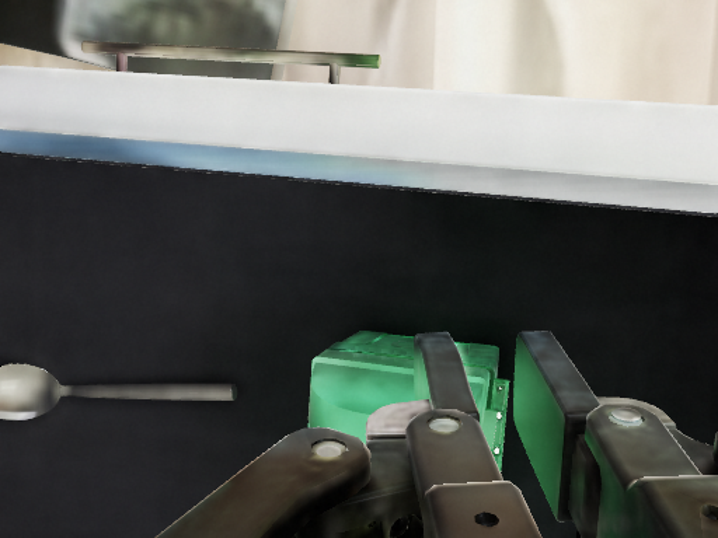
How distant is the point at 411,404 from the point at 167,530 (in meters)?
0.054

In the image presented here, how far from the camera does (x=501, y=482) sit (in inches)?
3.91

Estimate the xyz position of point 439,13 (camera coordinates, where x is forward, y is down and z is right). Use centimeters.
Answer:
(54.4, -17.7, 5.6)

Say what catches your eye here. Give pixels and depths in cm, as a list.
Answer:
- teaspoon (17,381): 47.3 cm

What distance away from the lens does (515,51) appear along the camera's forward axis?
53.6 cm

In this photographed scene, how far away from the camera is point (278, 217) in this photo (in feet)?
1.381

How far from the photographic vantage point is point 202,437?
17.74 inches

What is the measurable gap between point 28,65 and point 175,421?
33.8cm

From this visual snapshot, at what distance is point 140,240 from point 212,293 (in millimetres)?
51

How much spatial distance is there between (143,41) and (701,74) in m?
0.351

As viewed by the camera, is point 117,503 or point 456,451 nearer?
point 456,451

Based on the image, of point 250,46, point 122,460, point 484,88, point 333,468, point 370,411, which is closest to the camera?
point 333,468

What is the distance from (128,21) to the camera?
44.0 centimetres

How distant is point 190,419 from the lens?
451 mm

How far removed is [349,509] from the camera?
11.3 cm

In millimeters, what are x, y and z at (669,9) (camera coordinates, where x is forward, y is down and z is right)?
(510, -169, 201)

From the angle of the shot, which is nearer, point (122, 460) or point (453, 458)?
point (453, 458)

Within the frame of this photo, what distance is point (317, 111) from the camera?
0.186m
